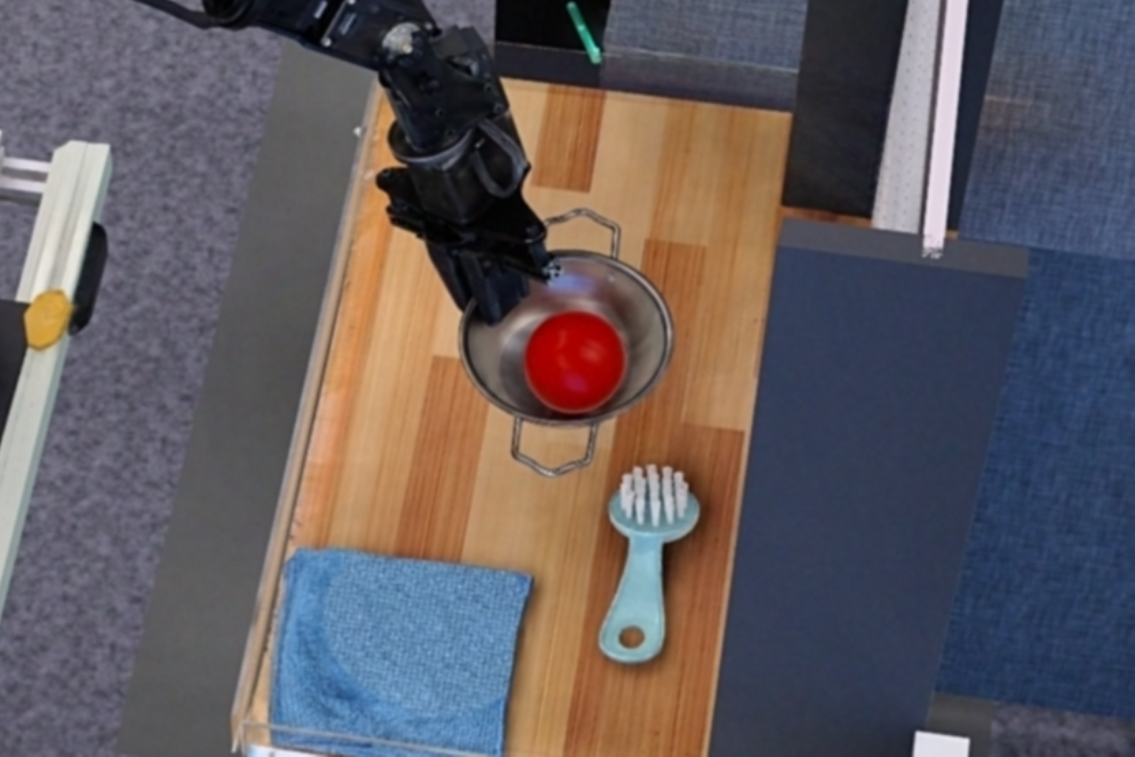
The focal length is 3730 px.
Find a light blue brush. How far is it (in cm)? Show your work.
Position in the image: (645, 517)
Endpoints: (642, 661), (656, 471)
Size in the image = sqrt((656 - 642)**2 + (661 - 471)**2) = 191 px
Real size ~ 9.1 cm
Depth = focal length * real size / size in the image = 3730 * 9.1 / 191 = 177.7 cm
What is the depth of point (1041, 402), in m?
2.068
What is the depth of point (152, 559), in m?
2.416
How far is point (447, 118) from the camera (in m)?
1.609
